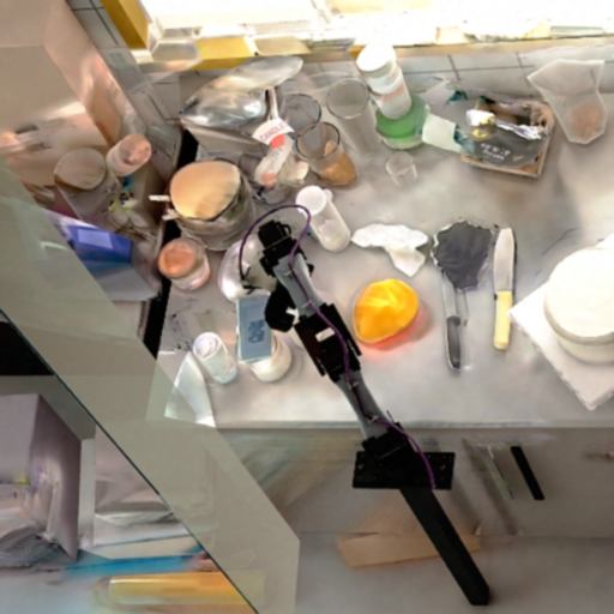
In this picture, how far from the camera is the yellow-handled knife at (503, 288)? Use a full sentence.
From the look of it, the yellow-handled knife at (503, 288) is 4.47 m from the camera.
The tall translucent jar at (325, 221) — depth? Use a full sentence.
The photo places the tall translucent jar at (325, 221) at a depth of 4.54 m.
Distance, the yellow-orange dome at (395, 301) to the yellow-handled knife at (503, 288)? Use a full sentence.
The segment joining the yellow-orange dome at (395, 301) and the yellow-handled knife at (503, 288) has a length of 0.23 m.
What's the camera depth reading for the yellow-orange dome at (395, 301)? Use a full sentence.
The photo places the yellow-orange dome at (395, 301) at a depth of 4.47 m.
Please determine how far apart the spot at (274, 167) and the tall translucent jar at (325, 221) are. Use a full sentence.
The estimated distance from the tall translucent jar at (325, 221) to the spot at (274, 167) is 0.22 m.
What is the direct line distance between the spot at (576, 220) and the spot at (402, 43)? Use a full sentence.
The estimated distance from the spot at (402, 43) to the spot at (576, 220) is 0.54 m.
